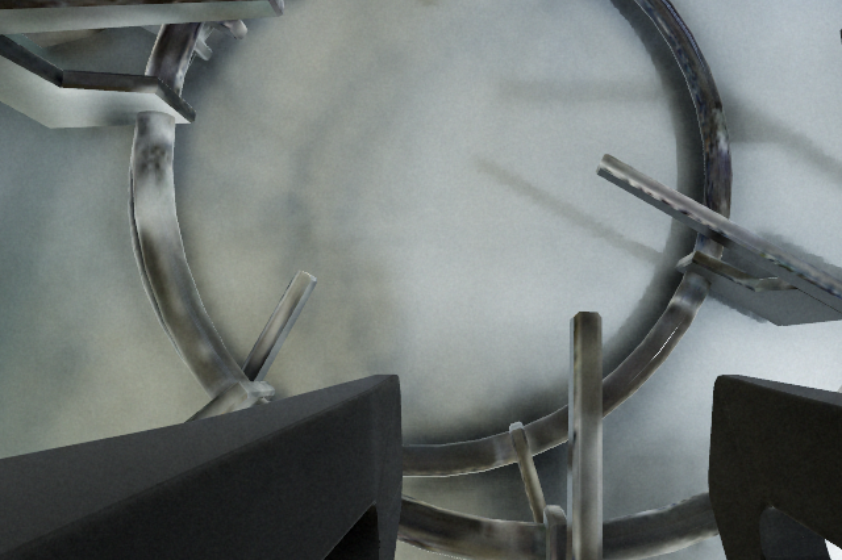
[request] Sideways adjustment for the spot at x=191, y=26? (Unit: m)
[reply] 0.065 m left, roughly.
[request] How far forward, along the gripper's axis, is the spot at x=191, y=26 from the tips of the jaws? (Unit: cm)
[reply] Estimated 6.7 cm.
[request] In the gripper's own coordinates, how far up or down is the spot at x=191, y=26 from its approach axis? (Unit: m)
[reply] The gripper should go 0.046 m up.
